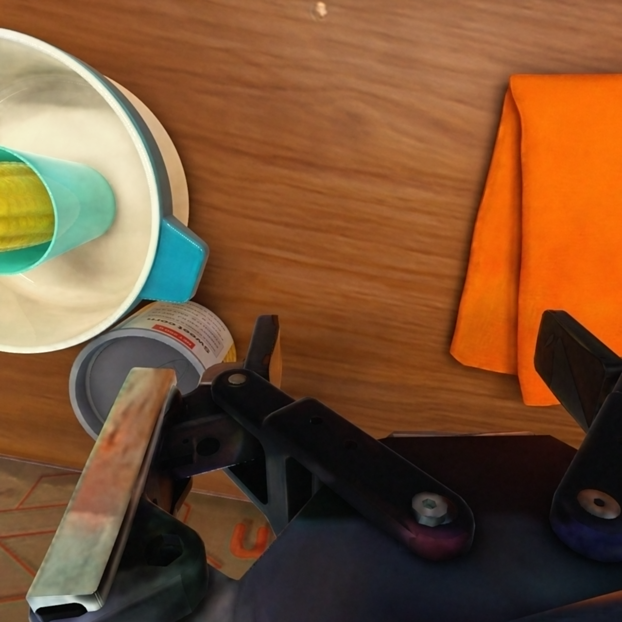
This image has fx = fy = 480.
Of the pair the spot at pixel x=542, y=281 and the spot at pixel x=3, y=157, the one farther out is the spot at pixel x=542, y=281.
Of the two, the spot at pixel x=208, y=22 and the spot at pixel x=467, y=386, the one nearest the camera is the spot at pixel x=208, y=22.
The estimated depth of the turquoise cup near x=90, y=211 from the camera is eight inches.
From the viewpoint of this photo, the spot at pixel x=142, y=209 is ten inches away.
The image puts the spot at pixel x=373, y=25 at a depth of nine inches.
